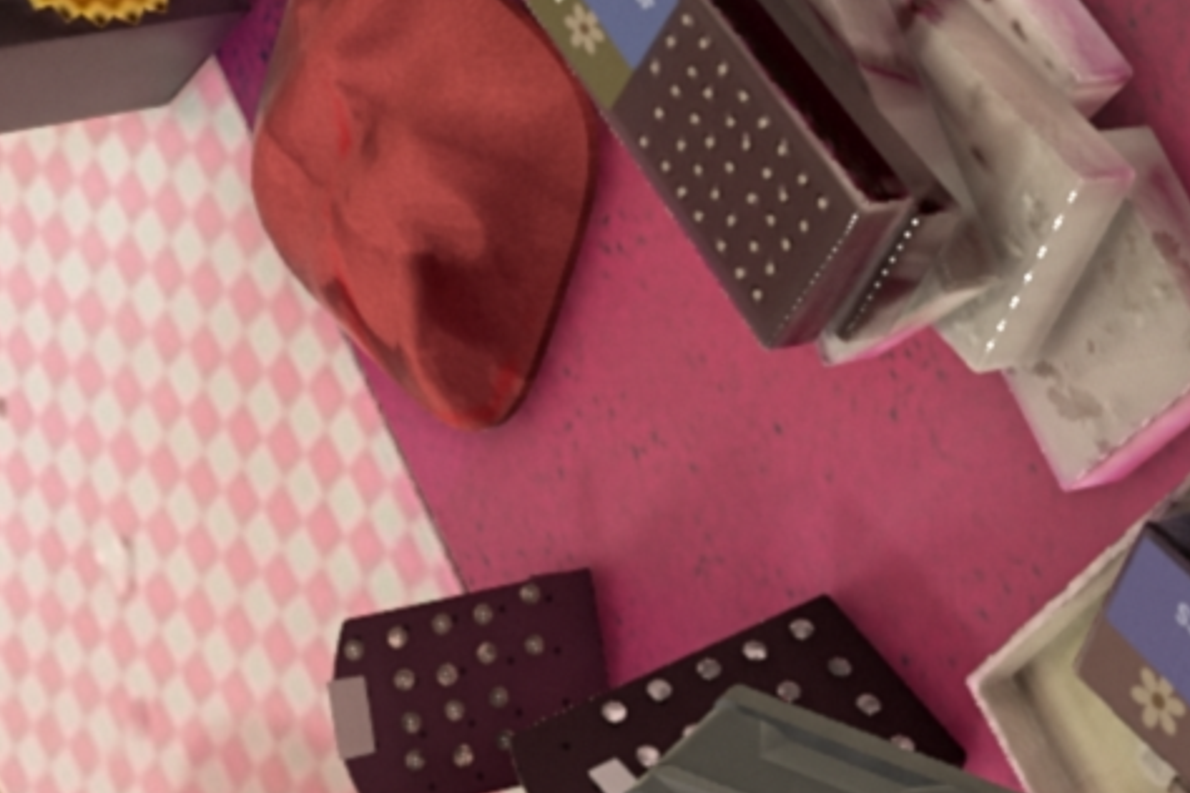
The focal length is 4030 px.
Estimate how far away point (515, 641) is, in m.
1.082
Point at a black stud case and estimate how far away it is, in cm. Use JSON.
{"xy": [664, 6], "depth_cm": 92.3}
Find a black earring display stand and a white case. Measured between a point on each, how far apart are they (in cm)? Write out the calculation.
Black earring display stand: at (468, 668), depth: about 107.4 cm
White case: at (1158, 302), depth: about 90.7 cm
Offset across the image: about 20.0 cm
Depth offset = 107.4 - 90.7 = 16.7 cm
Total distance = sqrt(offset across the image^2 + depth offset^2) = sqrt(20.0^2 + 16.7^2) = 26.1 cm
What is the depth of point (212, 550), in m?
1.236
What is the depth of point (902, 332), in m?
0.931
